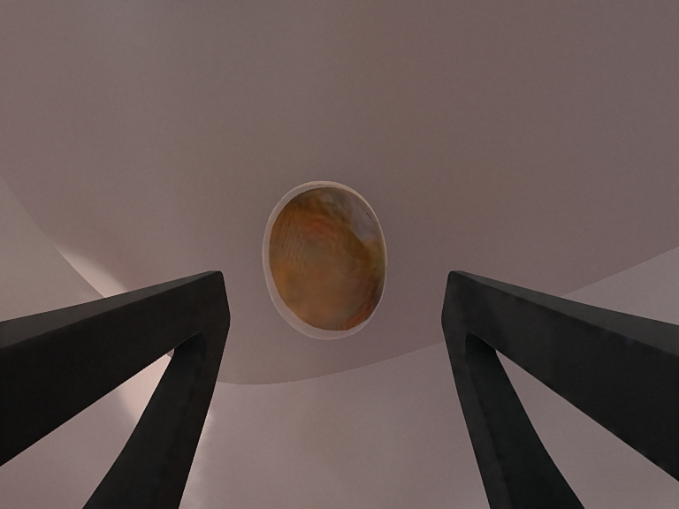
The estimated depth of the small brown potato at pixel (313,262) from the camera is 3.1 inches.
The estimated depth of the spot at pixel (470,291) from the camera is 2.5 inches.
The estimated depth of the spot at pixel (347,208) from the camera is 3.1 inches.
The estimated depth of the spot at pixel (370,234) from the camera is 3.3 inches.
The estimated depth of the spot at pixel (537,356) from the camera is 1.7 inches.
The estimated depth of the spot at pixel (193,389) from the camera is 2.4 inches.
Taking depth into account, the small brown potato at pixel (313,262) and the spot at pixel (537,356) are 1.9 inches apart.
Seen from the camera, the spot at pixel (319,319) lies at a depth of 3.5 inches.
